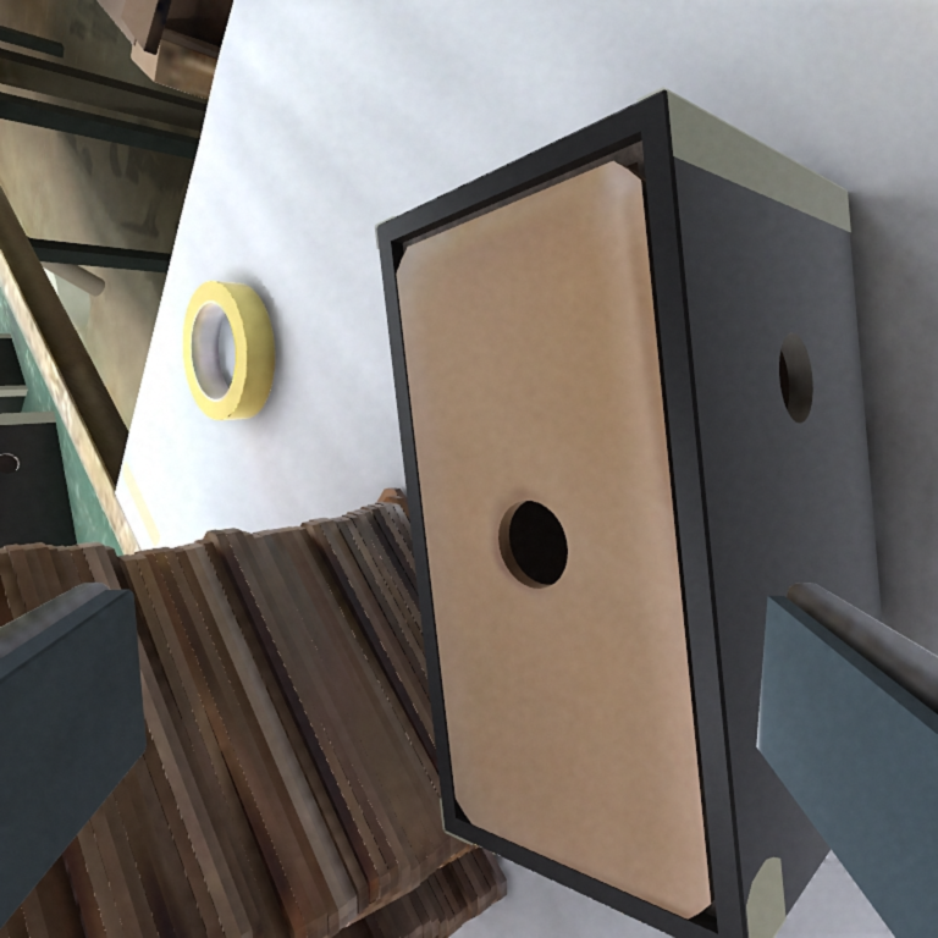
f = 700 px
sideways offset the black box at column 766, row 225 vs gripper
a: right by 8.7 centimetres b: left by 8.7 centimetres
a
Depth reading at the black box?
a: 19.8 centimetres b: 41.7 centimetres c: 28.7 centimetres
a
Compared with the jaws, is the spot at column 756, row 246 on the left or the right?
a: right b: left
a
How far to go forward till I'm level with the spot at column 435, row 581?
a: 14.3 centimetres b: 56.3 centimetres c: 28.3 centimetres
a
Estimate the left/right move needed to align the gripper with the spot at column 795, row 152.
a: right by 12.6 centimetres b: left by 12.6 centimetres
a
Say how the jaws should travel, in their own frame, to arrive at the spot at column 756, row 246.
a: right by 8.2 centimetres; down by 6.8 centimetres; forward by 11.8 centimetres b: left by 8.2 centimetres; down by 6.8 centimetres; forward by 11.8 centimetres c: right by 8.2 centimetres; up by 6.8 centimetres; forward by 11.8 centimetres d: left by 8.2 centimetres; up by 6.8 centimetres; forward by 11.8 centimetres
c
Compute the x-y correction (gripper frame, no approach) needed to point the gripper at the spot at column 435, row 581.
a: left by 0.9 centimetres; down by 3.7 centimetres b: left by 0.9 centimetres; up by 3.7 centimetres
a
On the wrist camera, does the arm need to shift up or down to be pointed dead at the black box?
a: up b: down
a
